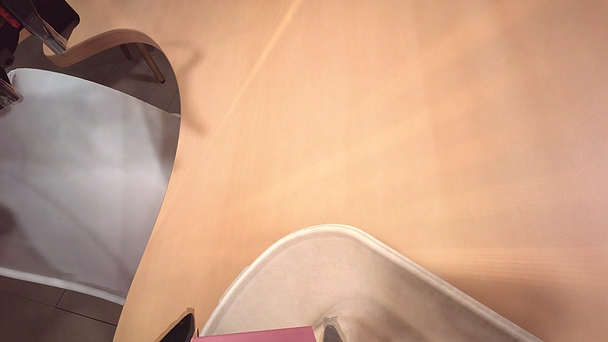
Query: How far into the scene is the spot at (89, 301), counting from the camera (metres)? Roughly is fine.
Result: From the lens, the spot at (89, 301) is about 1.50 metres away.
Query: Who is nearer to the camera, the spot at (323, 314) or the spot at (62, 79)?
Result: From the camera's viewpoint, the closer of the spot at (323, 314) and the spot at (62, 79) is the spot at (323, 314).
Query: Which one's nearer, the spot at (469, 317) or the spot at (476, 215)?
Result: Of the spot at (469, 317) and the spot at (476, 215), the one in front from the camera's view is the spot at (469, 317).
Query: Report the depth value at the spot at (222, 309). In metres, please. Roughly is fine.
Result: The depth at the spot at (222, 309) is 0.23 metres.
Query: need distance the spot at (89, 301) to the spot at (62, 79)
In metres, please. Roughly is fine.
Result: Taking depth into account, the spot at (89, 301) and the spot at (62, 79) are 1.11 metres apart.
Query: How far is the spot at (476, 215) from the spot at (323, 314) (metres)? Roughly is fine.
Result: Going straight from the spot at (476, 215) to the spot at (323, 314) covers 0.10 metres.
